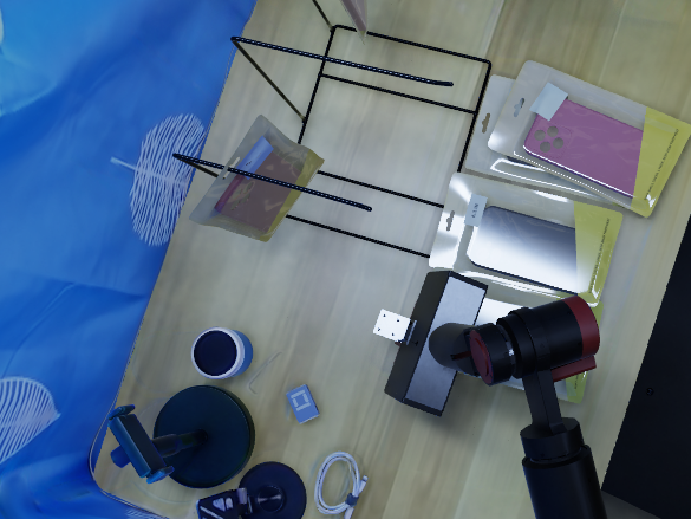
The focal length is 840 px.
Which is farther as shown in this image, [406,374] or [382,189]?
[382,189]

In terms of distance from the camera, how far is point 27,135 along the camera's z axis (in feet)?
2.418

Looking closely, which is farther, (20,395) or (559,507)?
(20,395)

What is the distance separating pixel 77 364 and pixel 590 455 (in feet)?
1.937

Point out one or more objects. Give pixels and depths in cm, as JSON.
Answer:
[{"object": "dark phone holder stand", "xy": [213, 445], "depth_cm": 104.4}, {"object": "dark phone case packet", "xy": [560, 245], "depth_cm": 99.7}, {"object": "pink phone case packet", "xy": [573, 117], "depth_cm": 100.1}, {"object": "black wire rack", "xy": [262, 45], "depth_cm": 80.6}]

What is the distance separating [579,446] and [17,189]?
0.551 meters

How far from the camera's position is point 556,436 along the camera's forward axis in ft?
2.225

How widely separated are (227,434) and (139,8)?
503mm

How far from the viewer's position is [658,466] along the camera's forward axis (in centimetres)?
135.6

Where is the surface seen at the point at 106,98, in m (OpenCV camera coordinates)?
(-0.246, -0.166, 0.891)

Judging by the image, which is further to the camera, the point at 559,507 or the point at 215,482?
the point at 215,482

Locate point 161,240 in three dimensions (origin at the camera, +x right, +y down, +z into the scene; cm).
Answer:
(-23.4, -2.4, 108.6)

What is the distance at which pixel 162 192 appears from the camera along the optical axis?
3.455 feet

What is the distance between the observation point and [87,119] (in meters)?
0.876

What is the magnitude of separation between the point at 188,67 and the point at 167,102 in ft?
0.161

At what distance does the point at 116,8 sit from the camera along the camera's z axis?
84.3cm

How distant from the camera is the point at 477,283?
2.737 feet

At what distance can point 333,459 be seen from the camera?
1.027 meters
